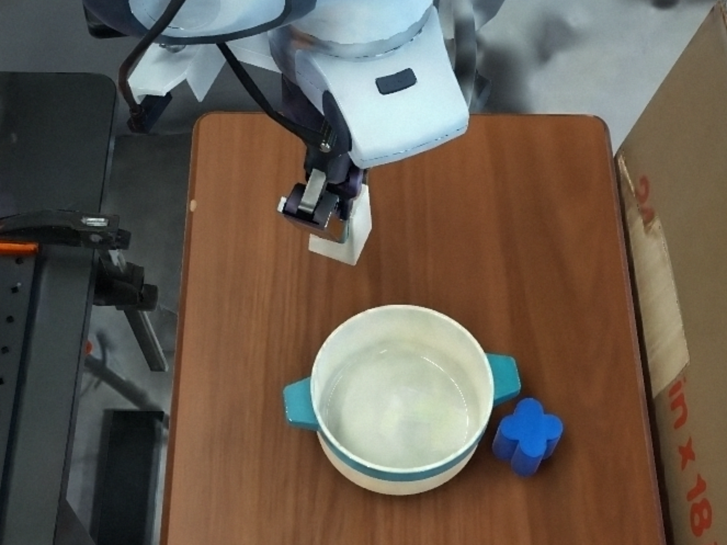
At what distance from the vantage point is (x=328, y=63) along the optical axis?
1.925 ft

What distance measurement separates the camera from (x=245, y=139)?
0.960 m

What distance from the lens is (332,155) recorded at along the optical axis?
26.49 inches

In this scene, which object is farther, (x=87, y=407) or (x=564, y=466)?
(x=87, y=407)

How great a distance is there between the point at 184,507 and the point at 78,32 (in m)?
0.712

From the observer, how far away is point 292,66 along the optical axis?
611 millimetres

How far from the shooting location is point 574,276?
89.8 cm

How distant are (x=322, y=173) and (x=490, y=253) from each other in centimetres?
25.6

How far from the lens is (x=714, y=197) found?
81.8 centimetres

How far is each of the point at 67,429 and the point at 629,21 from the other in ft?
4.913

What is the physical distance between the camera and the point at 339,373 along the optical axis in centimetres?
84.6

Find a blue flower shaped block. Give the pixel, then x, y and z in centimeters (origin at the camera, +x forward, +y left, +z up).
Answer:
(531,435), at (78.9, -11.5, -11.2)

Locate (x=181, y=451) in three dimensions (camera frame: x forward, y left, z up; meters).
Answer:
(0.821, 0.129, -0.127)

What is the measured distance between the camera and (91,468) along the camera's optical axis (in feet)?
5.239

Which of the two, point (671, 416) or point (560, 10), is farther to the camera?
point (560, 10)

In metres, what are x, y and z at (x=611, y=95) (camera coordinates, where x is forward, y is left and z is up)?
(1.959, -0.418, 0.298)

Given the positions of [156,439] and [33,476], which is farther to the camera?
[156,439]

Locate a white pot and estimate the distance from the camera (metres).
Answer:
(387,382), 0.846 metres

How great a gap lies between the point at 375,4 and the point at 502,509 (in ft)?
1.280
